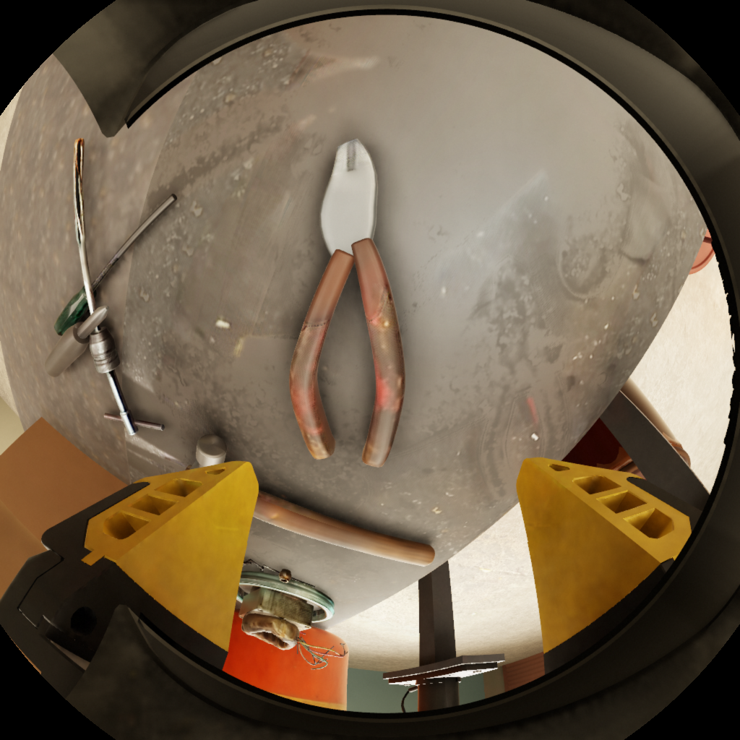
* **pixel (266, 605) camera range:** 287 millimeters
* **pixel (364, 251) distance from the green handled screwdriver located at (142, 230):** 139 millimeters
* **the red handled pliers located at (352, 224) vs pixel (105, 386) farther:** pixel (105, 386)
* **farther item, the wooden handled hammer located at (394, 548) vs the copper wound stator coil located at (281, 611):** the copper wound stator coil
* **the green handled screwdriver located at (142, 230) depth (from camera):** 138 millimeters
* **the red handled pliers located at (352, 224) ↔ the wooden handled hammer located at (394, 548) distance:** 245 millimeters
